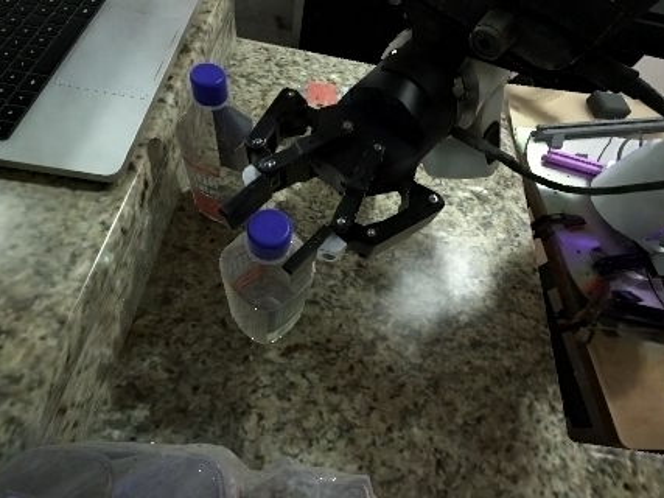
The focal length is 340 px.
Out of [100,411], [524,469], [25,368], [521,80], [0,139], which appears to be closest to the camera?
[25,368]

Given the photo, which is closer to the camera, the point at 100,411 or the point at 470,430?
the point at 100,411

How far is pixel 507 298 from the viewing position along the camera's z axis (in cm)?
43.3

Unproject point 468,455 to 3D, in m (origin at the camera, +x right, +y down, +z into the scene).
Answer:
(0.132, 0.201, 0.340)

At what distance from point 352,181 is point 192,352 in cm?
24.5

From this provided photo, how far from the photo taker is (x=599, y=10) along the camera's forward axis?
162 millimetres

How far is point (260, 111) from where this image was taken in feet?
1.664

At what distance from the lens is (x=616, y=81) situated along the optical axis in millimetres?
172

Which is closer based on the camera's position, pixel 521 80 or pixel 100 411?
pixel 100 411

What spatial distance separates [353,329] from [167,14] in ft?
1.327

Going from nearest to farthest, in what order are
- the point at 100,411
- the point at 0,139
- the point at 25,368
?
the point at 25,368 → the point at 0,139 → the point at 100,411

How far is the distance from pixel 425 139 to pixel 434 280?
233mm

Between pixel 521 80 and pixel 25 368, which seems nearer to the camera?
pixel 25 368

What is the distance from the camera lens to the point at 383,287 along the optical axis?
0.408 m

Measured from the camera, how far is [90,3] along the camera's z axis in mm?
351

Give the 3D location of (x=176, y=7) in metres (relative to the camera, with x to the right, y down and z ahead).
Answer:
(-0.177, -0.274, 0.375)

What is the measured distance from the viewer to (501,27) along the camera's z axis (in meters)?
0.176

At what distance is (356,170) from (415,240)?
0.837 ft

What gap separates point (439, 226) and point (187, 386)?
35.7cm

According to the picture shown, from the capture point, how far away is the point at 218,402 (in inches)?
12.51

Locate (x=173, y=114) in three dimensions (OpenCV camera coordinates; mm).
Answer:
(-159, -135, 331)

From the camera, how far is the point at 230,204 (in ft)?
0.667

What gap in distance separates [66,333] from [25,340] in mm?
23
